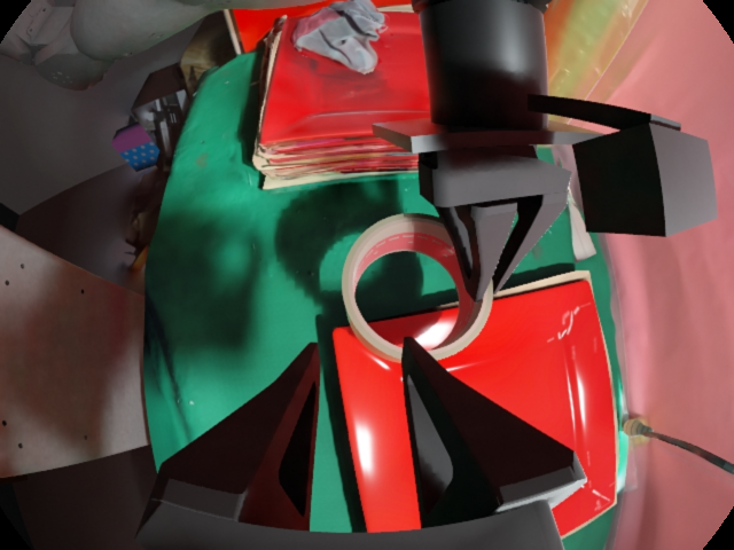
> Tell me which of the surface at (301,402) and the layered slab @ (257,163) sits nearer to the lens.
the surface at (301,402)
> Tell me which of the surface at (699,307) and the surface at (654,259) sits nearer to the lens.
the surface at (699,307)
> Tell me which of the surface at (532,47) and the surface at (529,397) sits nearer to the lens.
the surface at (532,47)
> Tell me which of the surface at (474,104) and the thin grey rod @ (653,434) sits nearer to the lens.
the surface at (474,104)
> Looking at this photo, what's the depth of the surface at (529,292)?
24.6 cm
